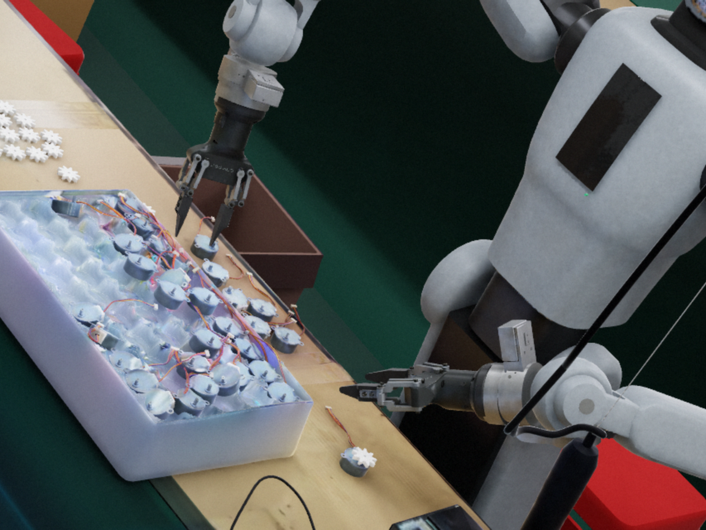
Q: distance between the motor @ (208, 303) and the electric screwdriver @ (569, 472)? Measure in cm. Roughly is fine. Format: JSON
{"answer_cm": 52}
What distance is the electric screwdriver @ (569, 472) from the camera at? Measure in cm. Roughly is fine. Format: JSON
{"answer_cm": 204}
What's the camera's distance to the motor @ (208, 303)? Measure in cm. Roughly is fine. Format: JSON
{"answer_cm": 230}
